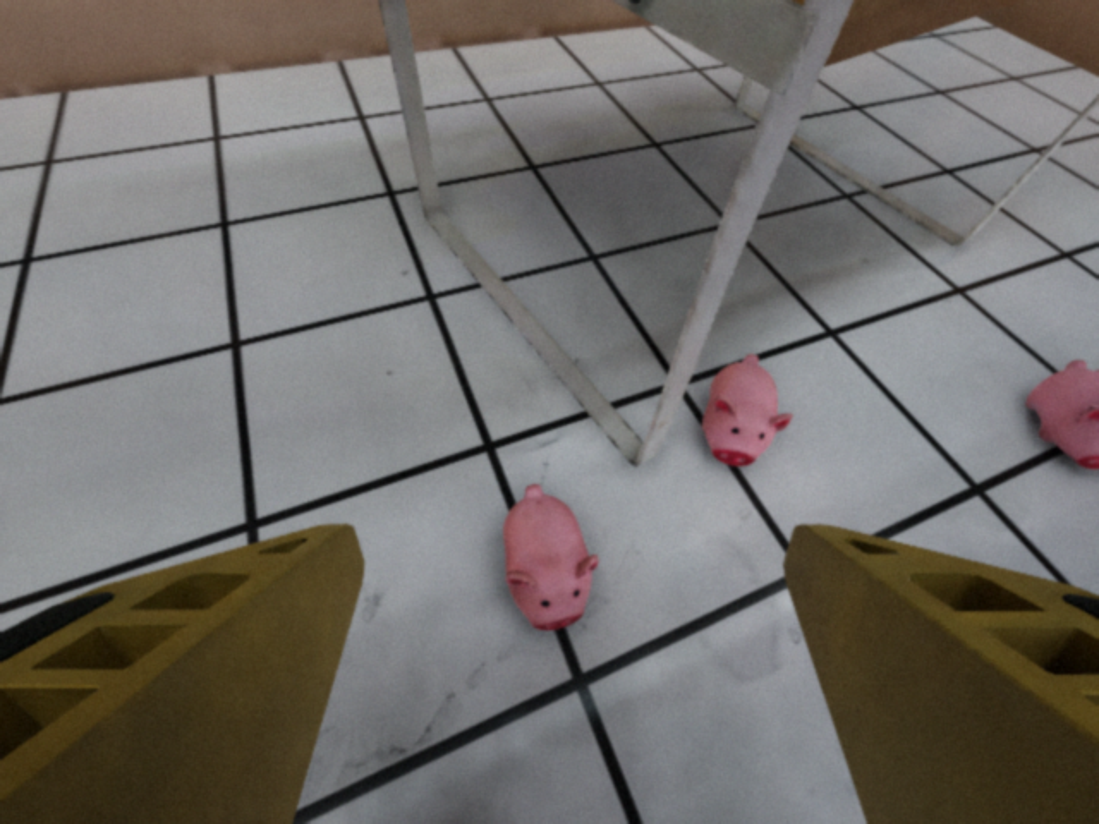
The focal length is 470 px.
Based on the photo, the length of the pink pig toy seen at (x=538, y=582) is estimated at 4.6 cm.
